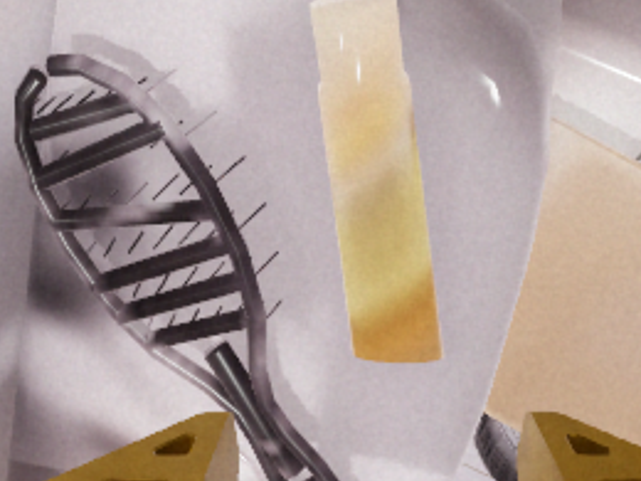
The camera is separated from the small yellow tube at pixel column 375, row 99 by 21 cm.
The Euclidean distance from point column 161, row 48 to the black hairbrush at pixel column 252, row 415 measures 11 cm.
The black hairbrush at pixel column 252, row 415 appears at a camera distance of 27 cm.
Measured point to point, the small yellow tube at pixel column 375, row 99 and point column 615, row 339 are 44 cm apart.
Between point column 200, row 127 and point column 615, row 339, the object deeper in the scene is point column 615, row 339.
